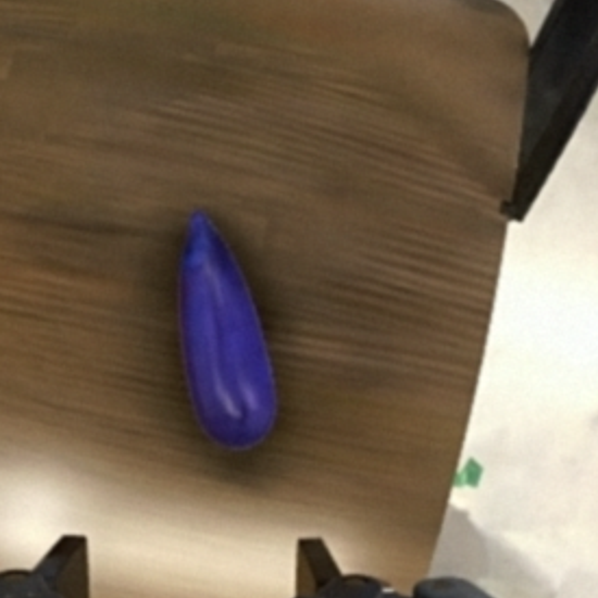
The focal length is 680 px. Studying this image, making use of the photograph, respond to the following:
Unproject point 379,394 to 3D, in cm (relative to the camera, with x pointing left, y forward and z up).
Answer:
(-3.3, 27.1, -3.8)

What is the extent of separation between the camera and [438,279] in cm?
27.7

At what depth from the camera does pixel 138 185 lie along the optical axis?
26.1 cm

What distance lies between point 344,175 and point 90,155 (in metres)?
0.10

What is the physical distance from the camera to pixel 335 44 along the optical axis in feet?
0.91

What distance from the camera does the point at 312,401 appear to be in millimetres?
267

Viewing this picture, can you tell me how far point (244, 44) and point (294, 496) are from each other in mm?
188

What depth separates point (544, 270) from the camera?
3.368 feet

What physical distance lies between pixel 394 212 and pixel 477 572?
2.898 feet

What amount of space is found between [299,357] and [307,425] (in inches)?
1.07

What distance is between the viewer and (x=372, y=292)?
27.3 centimetres

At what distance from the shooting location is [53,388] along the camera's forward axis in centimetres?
25.2

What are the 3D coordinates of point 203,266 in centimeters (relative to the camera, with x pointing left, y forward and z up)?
(3.4, 24.1, 1.2)

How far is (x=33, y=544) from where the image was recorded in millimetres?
247
